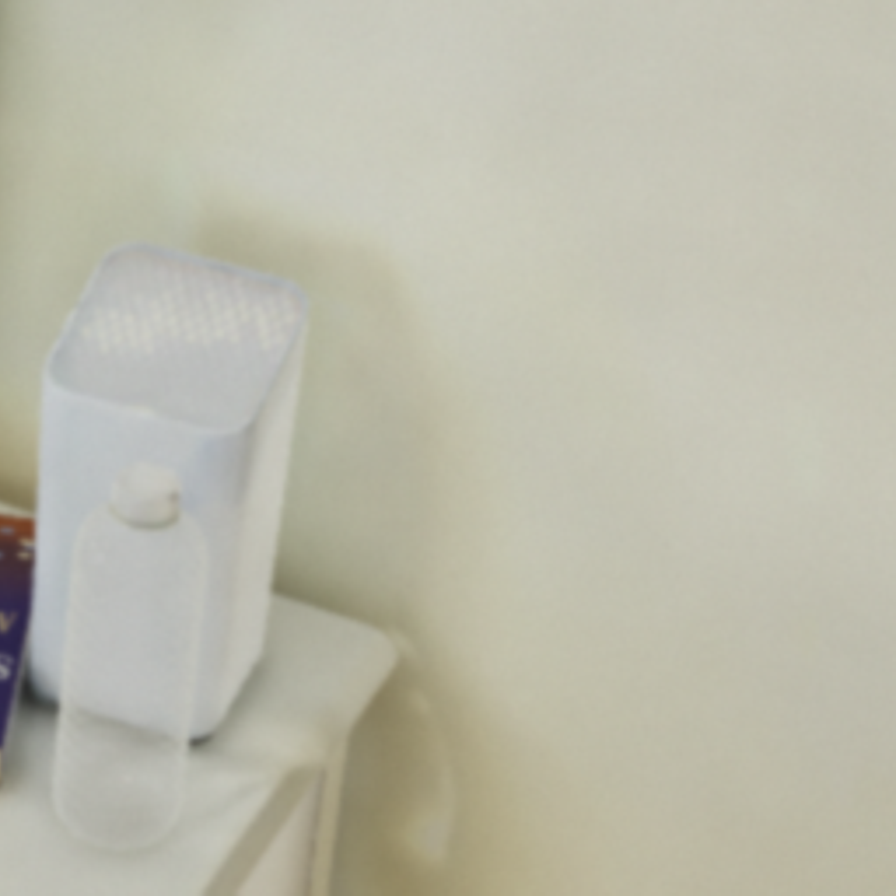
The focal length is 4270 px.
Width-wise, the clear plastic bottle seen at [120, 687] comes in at 6cm.
